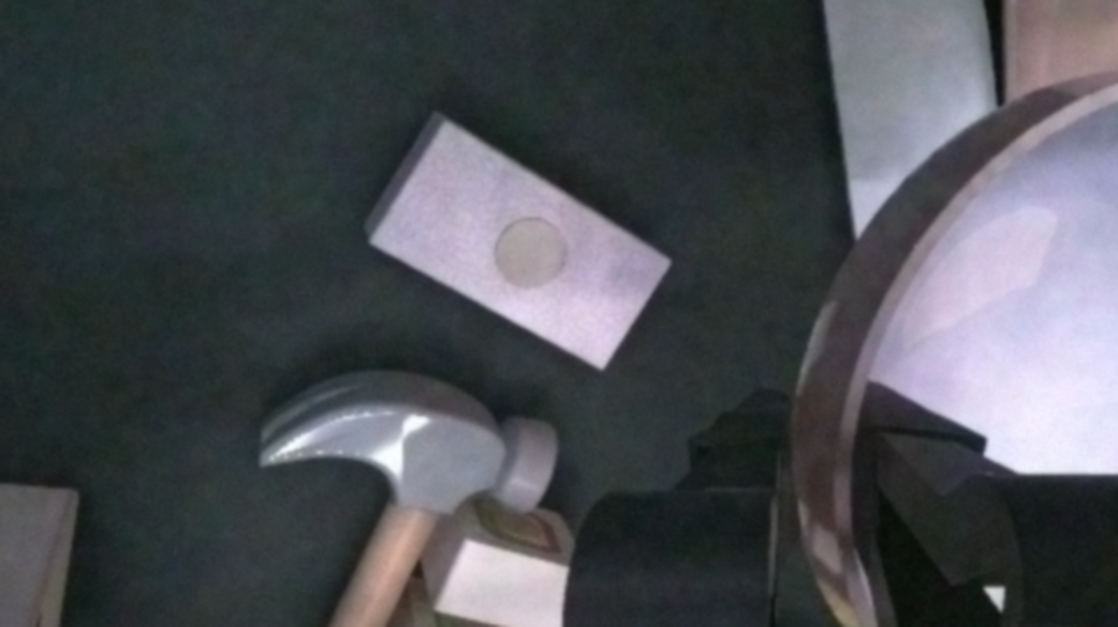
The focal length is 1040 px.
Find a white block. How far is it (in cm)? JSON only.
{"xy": [447, 202], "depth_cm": 25.9}
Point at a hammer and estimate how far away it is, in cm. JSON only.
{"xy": [427, 445], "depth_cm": 26.8}
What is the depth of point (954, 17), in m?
0.314
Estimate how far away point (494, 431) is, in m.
0.278
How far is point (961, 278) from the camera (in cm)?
18.5
